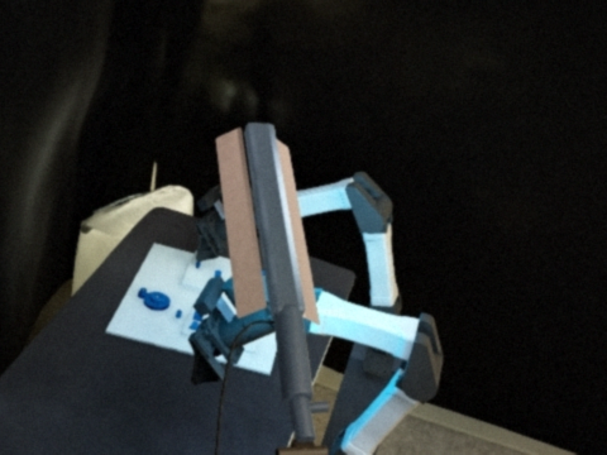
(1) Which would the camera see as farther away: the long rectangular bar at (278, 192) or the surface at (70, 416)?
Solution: the surface at (70, 416)
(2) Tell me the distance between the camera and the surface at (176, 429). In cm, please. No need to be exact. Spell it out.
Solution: one hundred seventy-eight centimetres
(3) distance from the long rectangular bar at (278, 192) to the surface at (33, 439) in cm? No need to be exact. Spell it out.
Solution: seventy-two centimetres
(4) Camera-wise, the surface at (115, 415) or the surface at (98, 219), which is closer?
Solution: the surface at (115, 415)
